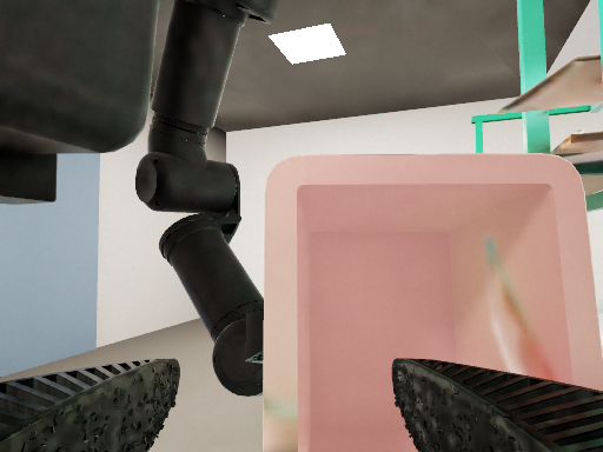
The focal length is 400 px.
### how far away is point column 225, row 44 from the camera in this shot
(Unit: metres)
0.493 m.

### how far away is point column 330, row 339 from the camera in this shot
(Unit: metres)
0.206 m.

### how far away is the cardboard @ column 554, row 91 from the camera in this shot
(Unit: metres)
0.617 m.

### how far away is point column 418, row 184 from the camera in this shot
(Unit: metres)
0.136 m.

